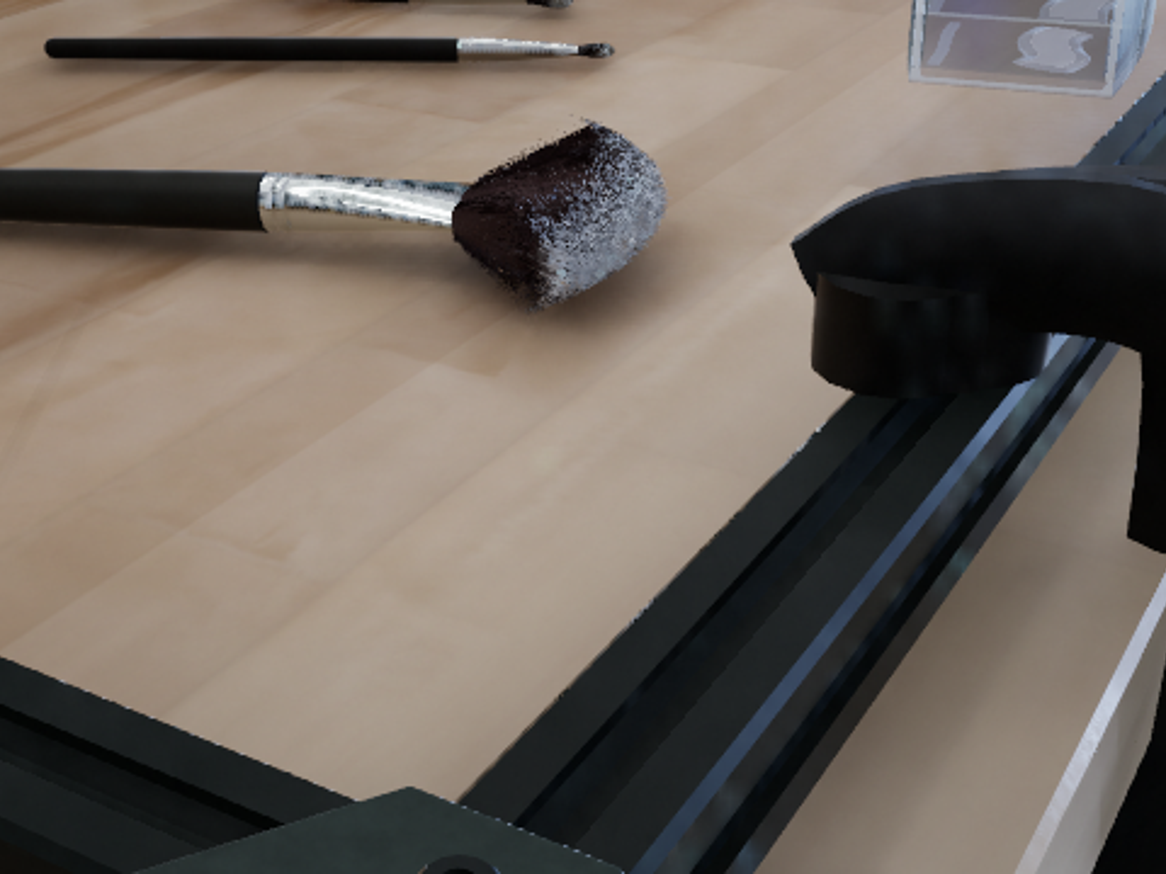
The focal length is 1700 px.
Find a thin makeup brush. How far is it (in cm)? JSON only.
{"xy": [368, 54], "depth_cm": 43.9}
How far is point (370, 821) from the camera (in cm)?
14.5
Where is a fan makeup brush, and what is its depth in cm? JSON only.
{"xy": [572, 226], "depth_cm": 29.0}
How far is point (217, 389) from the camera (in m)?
0.27
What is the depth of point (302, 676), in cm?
20.4
